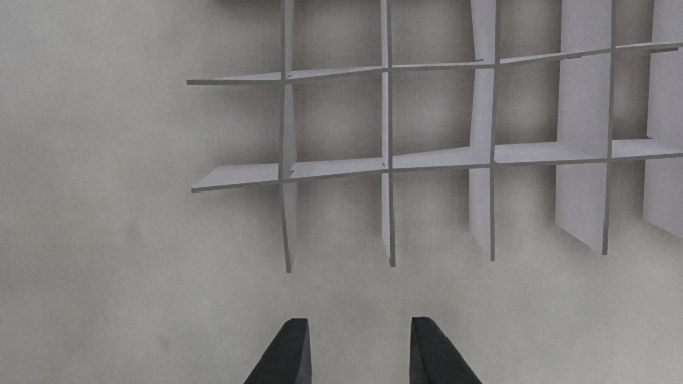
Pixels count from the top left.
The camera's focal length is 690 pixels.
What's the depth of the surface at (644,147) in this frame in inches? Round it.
It's 6 inches away.
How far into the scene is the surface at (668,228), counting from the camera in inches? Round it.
Approximately 6 inches.
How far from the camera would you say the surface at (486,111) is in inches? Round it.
The depth is 5 inches.
